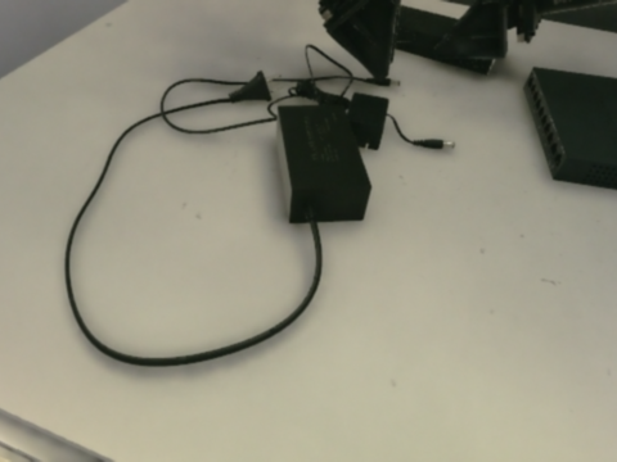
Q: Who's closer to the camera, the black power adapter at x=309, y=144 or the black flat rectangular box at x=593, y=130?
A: the black power adapter
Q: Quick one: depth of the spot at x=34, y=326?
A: 26.1 cm
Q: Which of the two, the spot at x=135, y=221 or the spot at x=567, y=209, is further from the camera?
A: the spot at x=567, y=209
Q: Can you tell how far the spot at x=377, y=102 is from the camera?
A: 41.2 cm
